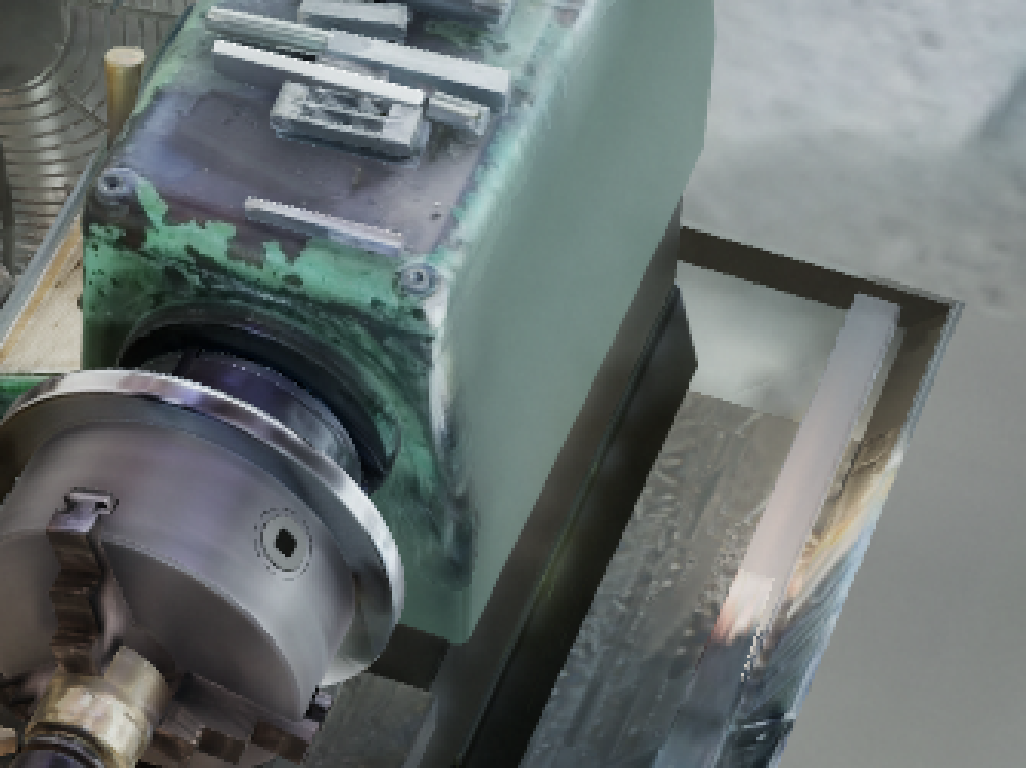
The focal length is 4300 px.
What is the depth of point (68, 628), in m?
1.94
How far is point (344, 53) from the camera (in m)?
2.06
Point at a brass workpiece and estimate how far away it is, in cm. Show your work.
Location: (81, 705)
Opposite edges: (52, 677), (149, 738)
Span in pixels = √((149 - 52)² + (738 - 677)²) = 115 px
Physical span ≈ 5.2 cm
Distance = focal length · physical span / span in pixels = 4300 · 5.2 / 115 = 194.4 cm
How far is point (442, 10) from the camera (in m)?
2.09
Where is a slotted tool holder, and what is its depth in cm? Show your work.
Location: (359, 120)
Opposite edges: (272, 109), (426, 140)
Span in pixels = √((426 - 272)² + (140 - 109)²) = 157 px
Physical span ≈ 7.4 cm
Distance = focal length · physical span / span in pixels = 4300 · 7.4 / 157 = 202.7 cm
